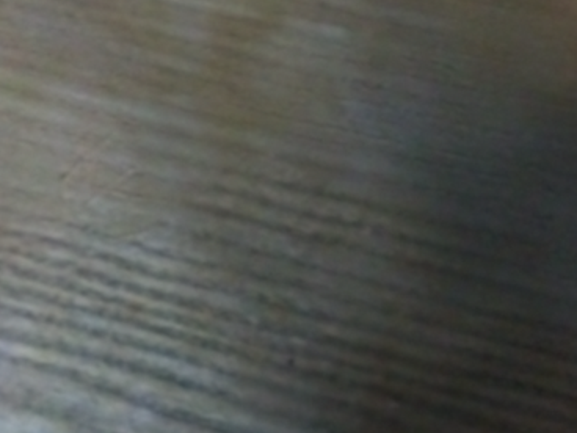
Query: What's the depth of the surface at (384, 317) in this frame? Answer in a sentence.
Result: The surface at (384, 317) sits 142 millimeters from the camera.
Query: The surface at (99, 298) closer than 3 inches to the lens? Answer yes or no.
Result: no
